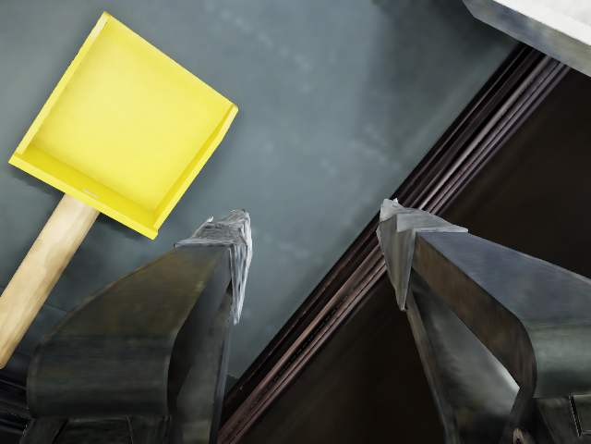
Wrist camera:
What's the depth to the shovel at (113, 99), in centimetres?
Maybe 23.6 cm.
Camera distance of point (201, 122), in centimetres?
It's 25.0 cm away.
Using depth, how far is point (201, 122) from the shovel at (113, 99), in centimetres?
Close to 3.9 cm.
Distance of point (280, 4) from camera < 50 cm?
Yes.
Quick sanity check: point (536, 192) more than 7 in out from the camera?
Yes.
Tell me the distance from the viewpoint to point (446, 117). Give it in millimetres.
Depth: 280 mm.
